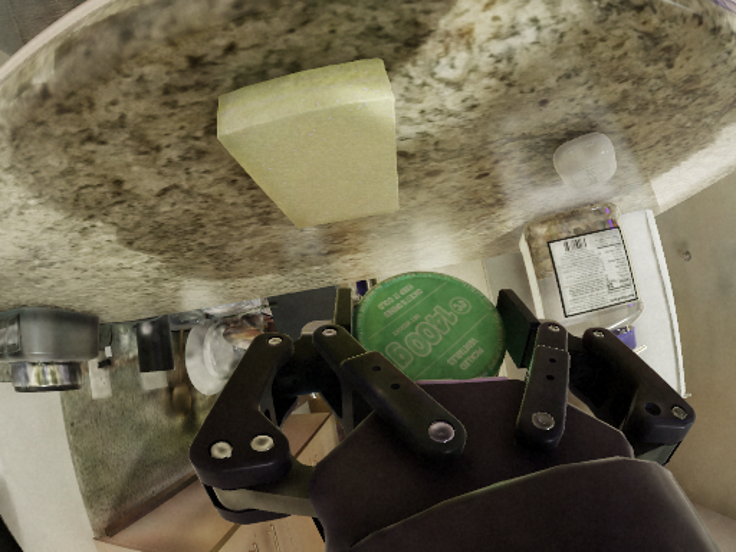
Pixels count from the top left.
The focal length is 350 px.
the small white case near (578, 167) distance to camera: 7.4 inches
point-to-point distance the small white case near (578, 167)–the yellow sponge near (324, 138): 6.4 inches
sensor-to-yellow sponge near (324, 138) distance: 5.1 inches
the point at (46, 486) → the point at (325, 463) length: 31.3 inches
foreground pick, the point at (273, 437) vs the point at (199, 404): the point at (273, 437)
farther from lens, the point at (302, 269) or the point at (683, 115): the point at (302, 269)
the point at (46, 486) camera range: 15.5 inches
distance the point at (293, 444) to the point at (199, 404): 16.9 inches
